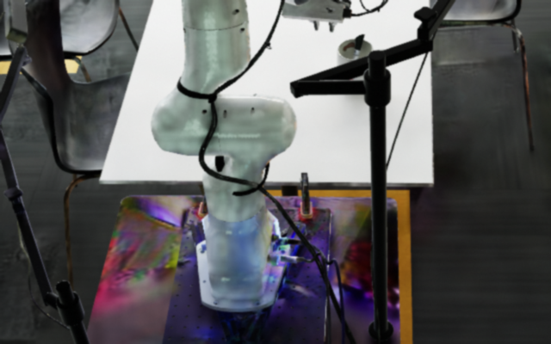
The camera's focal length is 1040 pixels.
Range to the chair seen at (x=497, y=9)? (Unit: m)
3.22 m
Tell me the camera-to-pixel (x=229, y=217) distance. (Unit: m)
1.92 m
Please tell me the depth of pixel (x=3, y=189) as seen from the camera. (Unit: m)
3.45 m
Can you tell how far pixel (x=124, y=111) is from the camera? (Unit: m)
2.56 m
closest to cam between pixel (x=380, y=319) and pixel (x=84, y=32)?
Pixel (x=380, y=319)
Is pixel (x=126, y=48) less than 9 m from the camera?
Yes
